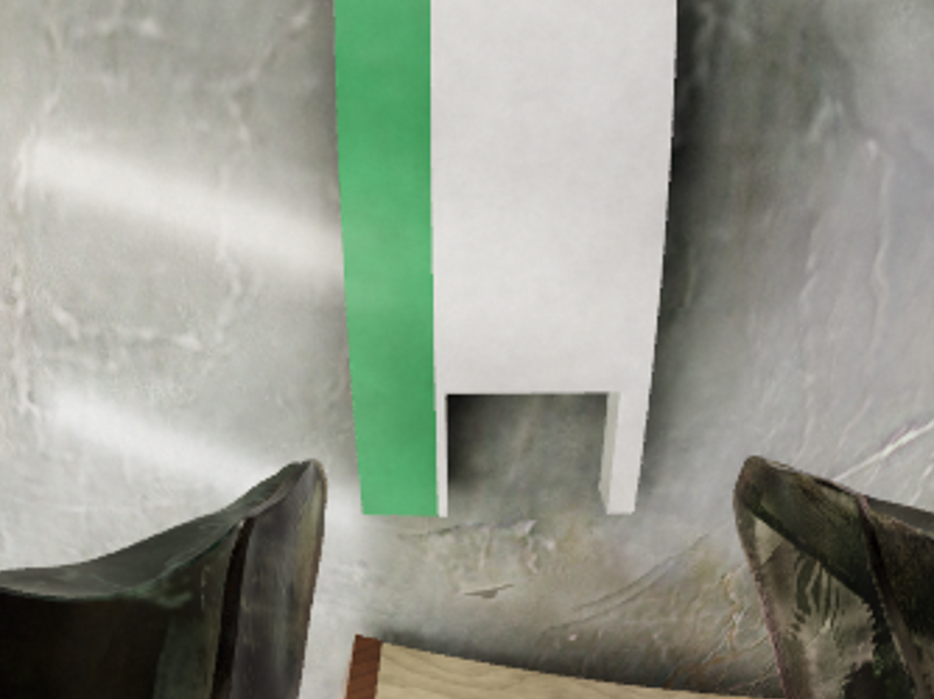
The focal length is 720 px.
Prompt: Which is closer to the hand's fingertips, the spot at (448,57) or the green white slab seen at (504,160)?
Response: That would be the green white slab seen at (504,160).

